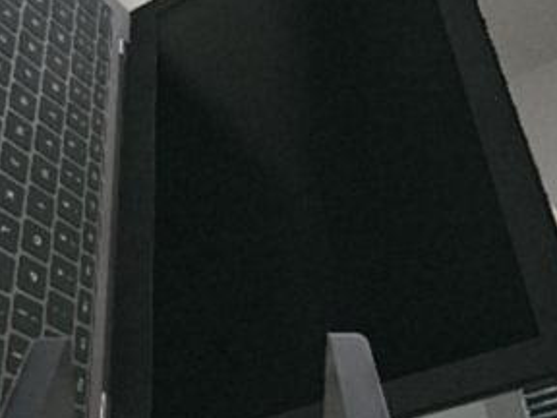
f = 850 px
the gray notebook near 138,177 vs point 401,297 farther: the gray notebook near 138,177
lens-to-point 202,372 distance: 14.4 inches
point 126,182/point 12,225 farther from lens: point 126,182
depth at point 29,273: 14.4 inches
dist point 29,273 to the gray notebook near 138,177: 4.0 inches
point 343,159 observed depth: 15.1 inches
